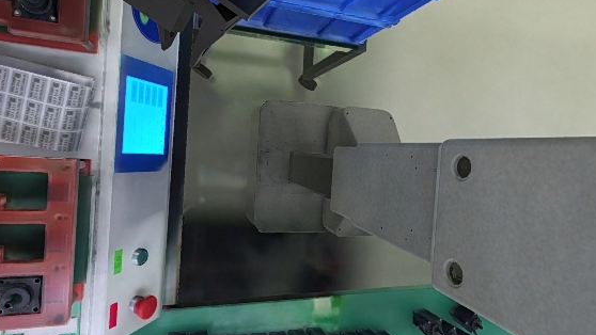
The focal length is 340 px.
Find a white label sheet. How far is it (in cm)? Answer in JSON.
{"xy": [40, 108], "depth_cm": 45.5}
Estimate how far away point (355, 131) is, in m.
1.21
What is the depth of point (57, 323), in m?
0.41
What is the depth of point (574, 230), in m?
0.27
